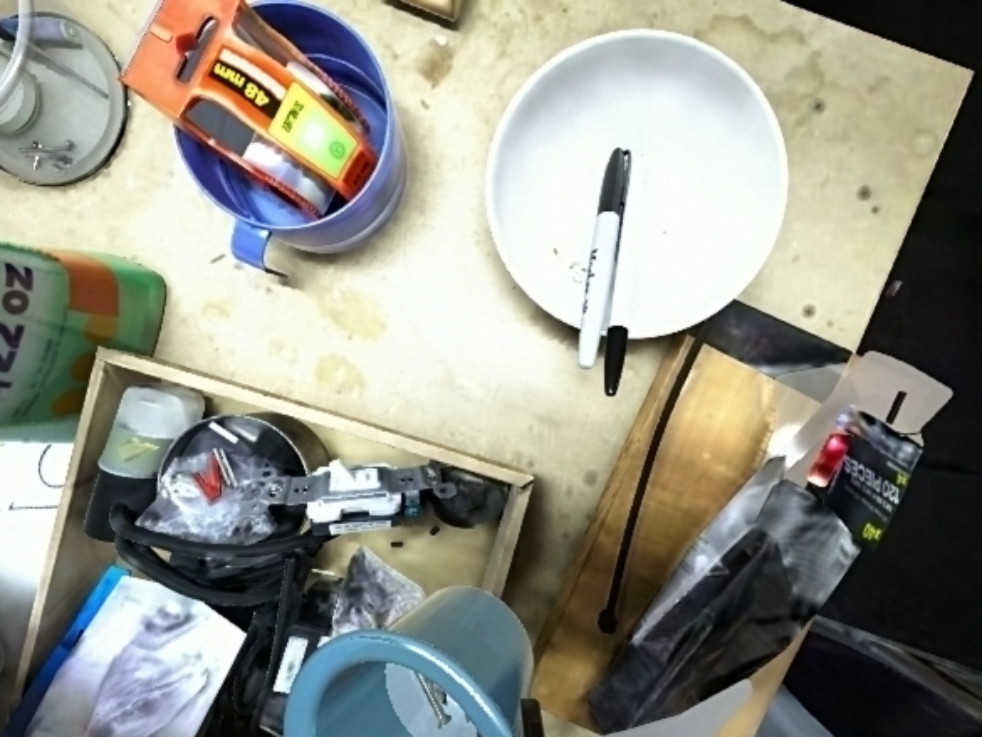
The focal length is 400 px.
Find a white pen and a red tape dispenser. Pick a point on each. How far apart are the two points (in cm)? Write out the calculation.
White pen: at (618, 313), depth: about 19.0 cm
Red tape dispenser: at (279, 128), depth: about 17.9 cm
Difference in the image plane: about 17.4 cm
Depth difference = 19.0 - 17.9 = 1.1 cm
Distance = sqrt(difference in the image plane^2 + depth difference^2) = sqrt(17.4^2 + 1.1^2) = 17.4 cm
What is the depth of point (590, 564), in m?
0.234
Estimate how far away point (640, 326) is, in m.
0.207
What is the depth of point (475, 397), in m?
0.249
